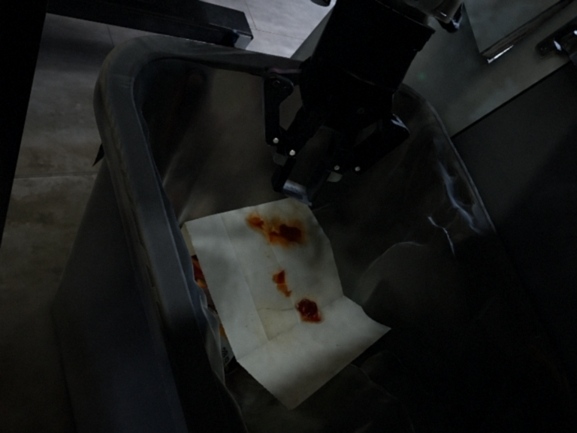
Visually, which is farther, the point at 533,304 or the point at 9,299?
the point at 9,299

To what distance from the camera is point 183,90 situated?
33.4 cm

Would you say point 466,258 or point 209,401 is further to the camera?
point 466,258

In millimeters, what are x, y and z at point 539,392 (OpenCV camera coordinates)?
(241, 169, 410)

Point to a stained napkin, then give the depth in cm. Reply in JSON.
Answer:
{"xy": [270, 283], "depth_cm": 45.3}

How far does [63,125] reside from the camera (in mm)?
829

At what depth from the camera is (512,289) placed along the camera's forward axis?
17.95 inches

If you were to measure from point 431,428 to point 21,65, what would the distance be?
440 mm

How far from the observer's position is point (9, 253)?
2.259 feet

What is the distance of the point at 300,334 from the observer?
1.482 ft

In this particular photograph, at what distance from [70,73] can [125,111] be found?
74.7 centimetres

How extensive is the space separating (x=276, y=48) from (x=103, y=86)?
115.1 centimetres

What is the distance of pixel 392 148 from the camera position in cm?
37.4

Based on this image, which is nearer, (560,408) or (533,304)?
(560,408)

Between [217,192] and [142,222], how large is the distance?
26.9 cm

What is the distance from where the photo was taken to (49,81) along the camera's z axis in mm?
852

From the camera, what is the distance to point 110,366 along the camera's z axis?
406mm

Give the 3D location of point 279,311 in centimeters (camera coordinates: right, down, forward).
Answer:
(-1.0, 10.1, 45.2)
